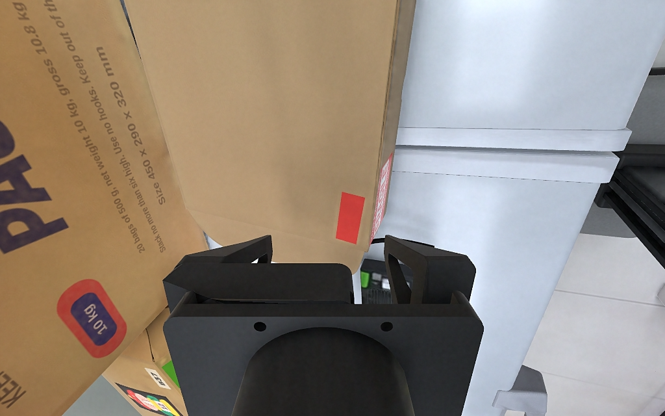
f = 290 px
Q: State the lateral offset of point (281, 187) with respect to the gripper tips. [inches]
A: 1.7 in left
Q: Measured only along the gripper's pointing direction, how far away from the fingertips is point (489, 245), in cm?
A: 9.5 cm
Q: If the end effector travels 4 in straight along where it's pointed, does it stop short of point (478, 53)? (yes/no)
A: no
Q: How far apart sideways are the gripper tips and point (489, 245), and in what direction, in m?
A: 0.166 m right
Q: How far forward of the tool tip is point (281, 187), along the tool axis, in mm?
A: 74 mm
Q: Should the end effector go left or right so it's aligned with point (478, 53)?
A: right
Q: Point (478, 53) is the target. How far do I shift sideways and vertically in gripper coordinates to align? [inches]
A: 4.5 in right, then 4.7 in up
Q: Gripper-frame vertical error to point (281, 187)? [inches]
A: 0.6 in up
